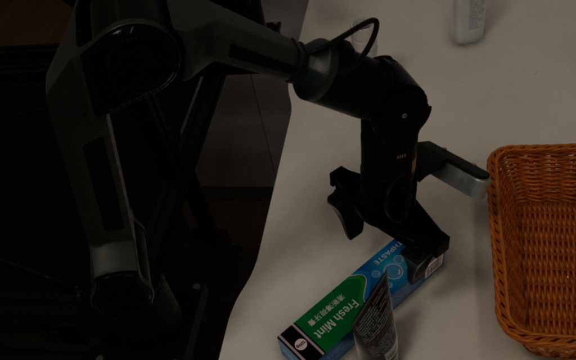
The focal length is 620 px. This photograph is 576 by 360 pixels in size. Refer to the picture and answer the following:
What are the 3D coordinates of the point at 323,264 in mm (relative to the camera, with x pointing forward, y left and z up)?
(843, -49, -116)

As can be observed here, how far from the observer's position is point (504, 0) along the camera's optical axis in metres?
1.23

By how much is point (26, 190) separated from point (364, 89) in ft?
2.32

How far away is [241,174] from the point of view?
1.91 m

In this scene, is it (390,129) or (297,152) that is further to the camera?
(297,152)

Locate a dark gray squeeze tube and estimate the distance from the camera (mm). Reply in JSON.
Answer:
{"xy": [383, 334], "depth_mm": 670}

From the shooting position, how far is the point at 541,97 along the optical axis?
101.0cm

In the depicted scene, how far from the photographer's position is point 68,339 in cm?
90.1

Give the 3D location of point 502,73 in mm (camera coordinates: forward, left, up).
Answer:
(1068, -371, 184)

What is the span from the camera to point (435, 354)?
72.6 cm

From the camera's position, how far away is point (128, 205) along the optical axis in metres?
0.61

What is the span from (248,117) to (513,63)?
82.6 cm

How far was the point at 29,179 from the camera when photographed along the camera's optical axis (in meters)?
1.05

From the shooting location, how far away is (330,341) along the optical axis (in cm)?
71.2

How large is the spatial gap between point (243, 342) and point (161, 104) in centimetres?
52.7

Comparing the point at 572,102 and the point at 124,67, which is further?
the point at 572,102

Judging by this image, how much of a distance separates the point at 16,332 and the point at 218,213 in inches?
36.26

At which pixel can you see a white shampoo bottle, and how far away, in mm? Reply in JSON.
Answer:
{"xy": [469, 17], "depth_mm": 1104}

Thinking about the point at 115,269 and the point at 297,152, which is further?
the point at 297,152
